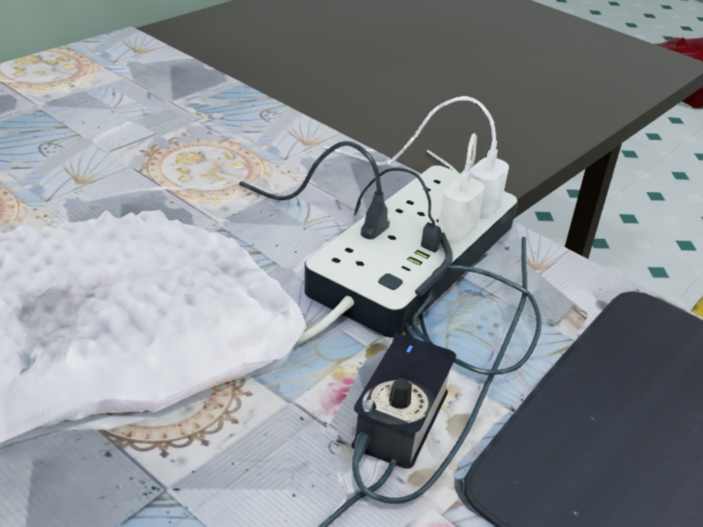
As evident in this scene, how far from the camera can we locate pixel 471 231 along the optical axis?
78.4cm

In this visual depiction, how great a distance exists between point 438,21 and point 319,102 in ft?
1.103

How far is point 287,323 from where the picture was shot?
671 millimetres

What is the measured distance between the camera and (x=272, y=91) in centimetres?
106.2

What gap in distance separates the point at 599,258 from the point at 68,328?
66.51 inches

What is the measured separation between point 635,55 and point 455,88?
12.59 inches

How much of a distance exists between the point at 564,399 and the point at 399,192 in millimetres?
268

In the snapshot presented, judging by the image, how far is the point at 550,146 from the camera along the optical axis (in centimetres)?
100.2

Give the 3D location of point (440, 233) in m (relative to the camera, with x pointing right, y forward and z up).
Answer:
(0.077, 0.749, 0.026)

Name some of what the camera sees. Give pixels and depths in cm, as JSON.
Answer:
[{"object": "white charger", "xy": [453, 207], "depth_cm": 75.3}, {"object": "black power cord", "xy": [536, 333], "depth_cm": 69.2}, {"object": "black speed controller box", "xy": [397, 383], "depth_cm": 59.4}, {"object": "white plastic bag", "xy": [24, 299], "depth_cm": 62.0}]

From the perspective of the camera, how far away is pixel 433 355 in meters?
0.643

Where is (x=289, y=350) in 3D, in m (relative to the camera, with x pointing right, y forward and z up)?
(-0.047, 0.673, -0.067)

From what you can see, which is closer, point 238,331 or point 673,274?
point 238,331

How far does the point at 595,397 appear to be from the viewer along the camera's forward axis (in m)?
0.668

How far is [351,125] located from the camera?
100.7 centimetres

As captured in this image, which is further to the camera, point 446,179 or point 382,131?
point 382,131

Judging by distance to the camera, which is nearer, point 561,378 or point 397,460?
point 397,460

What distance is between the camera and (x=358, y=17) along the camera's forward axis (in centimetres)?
127.3
